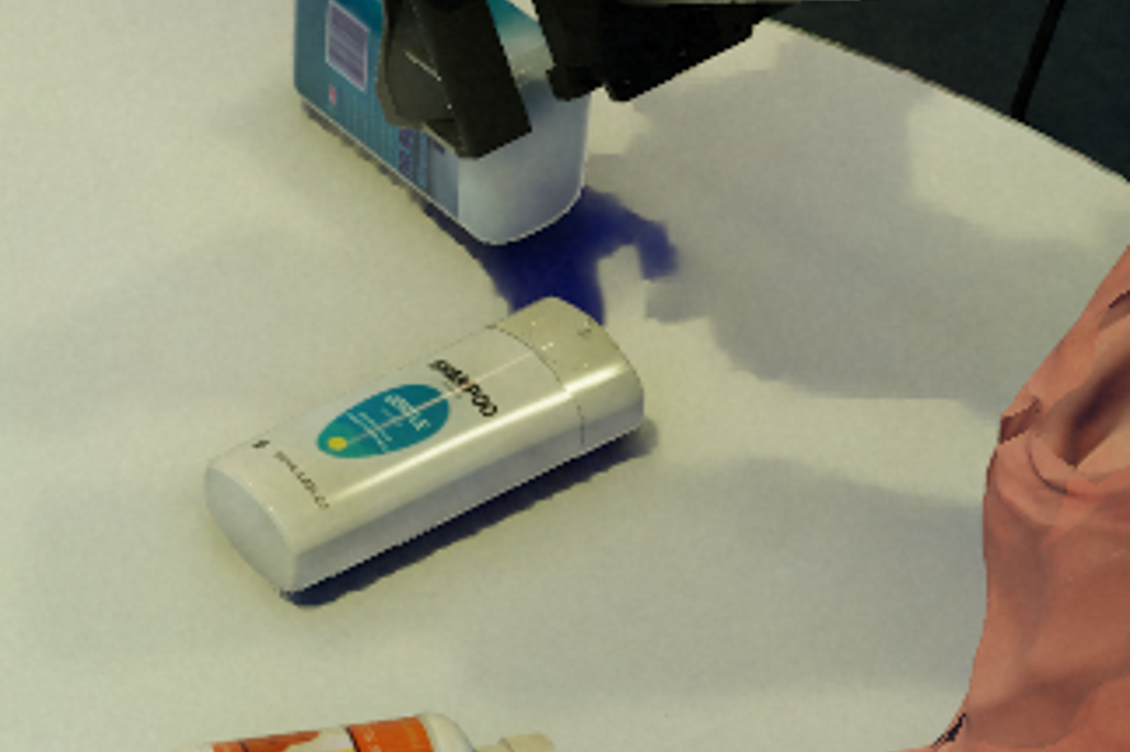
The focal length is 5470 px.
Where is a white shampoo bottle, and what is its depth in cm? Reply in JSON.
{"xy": [428, 442], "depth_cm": 148.4}
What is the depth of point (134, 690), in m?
1.452
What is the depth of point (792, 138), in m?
1.623
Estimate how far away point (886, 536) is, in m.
1.493
